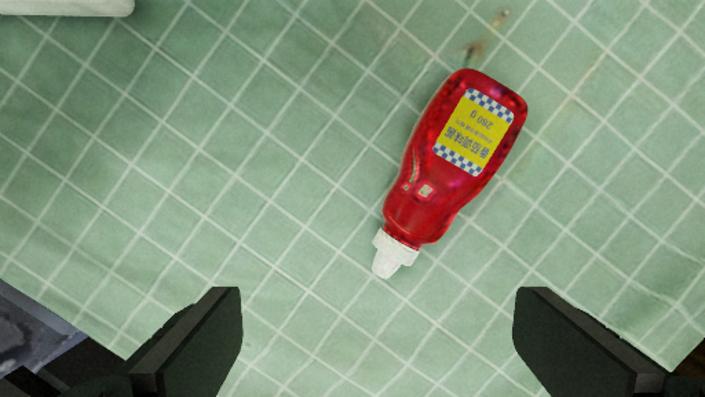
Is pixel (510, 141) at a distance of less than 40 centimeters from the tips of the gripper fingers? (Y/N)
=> Y.
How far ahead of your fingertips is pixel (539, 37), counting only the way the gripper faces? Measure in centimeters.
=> 19.4 centimeters.
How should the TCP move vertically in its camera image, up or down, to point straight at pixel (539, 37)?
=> Up.
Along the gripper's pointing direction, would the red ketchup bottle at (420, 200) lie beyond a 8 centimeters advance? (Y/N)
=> Y.
